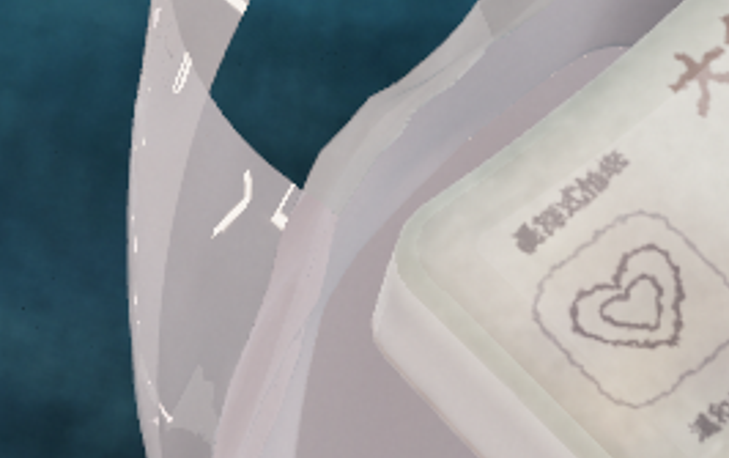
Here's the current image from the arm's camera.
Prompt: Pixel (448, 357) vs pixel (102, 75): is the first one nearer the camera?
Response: Yes

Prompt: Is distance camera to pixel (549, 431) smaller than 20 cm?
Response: No

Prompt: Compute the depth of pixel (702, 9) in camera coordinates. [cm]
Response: 38 cm

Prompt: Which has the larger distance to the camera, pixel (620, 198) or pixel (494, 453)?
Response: Pixel (494, 453)

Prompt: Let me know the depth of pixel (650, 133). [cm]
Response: 37 cm

